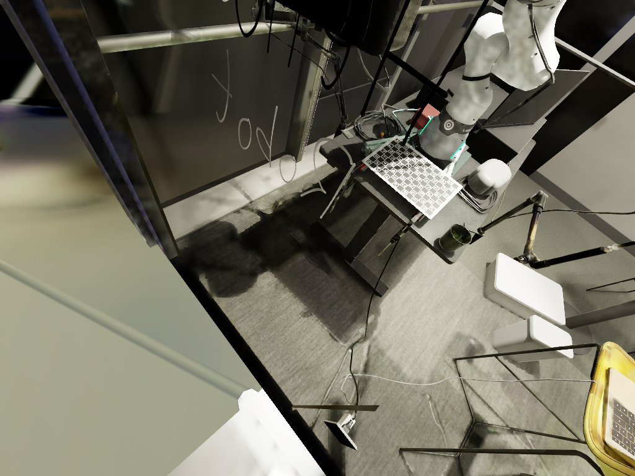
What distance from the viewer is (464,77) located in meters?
0.80

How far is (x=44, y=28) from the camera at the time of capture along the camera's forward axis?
60.4cm

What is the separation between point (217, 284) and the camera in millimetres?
1383

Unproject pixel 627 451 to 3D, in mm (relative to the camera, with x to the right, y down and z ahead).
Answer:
(741, 511, 641)

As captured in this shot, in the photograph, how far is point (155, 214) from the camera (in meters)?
1.08

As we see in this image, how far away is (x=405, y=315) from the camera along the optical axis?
1545mm

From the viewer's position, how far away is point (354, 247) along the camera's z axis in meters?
1.43

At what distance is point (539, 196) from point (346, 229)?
44.17 inches

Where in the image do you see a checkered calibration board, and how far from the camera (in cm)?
(420, 176), 91.3 cm

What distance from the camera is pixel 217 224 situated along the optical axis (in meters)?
1.56

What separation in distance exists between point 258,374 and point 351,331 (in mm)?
510

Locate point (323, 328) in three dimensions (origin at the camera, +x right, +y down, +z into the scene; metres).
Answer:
(0.031, 0.473, 1.394)

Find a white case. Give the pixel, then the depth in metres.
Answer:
[494,178], 0.970 metres

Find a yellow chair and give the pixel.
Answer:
(619, 361)

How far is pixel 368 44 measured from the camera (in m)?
0.17

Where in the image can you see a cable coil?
(495, 200)

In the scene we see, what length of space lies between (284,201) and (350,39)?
5.309 feet

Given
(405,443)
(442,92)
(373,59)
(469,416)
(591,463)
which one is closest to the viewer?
(442,92)

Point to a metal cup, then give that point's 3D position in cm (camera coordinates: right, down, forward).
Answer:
[464,237], at (46.2, -0.3, 84.3)

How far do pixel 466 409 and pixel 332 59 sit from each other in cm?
169.5

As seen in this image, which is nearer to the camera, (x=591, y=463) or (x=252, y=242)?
(x=591, y=463)

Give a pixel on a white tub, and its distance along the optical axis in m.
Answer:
(501,282), 1.652 m

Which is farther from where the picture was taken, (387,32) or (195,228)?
(195,228)
